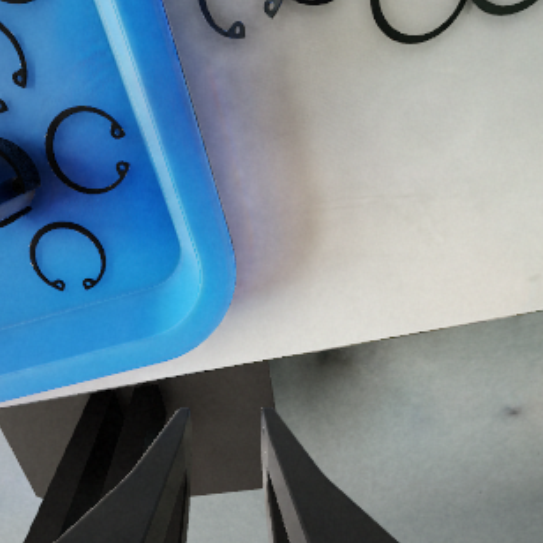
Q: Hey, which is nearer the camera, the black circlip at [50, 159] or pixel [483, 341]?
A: The black circlip at [50, 159], by the look of it.
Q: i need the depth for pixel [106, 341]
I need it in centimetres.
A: The depth is 16.9 centimetres.
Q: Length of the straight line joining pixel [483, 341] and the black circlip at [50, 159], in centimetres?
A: About 120.3 centimetres.
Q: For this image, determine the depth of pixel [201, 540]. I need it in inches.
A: 54.1 inches from the camera.
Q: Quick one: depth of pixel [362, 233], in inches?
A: I'd say 7.7 inches.
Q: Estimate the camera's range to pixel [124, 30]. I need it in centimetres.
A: Depth: 12.3 centimetres.
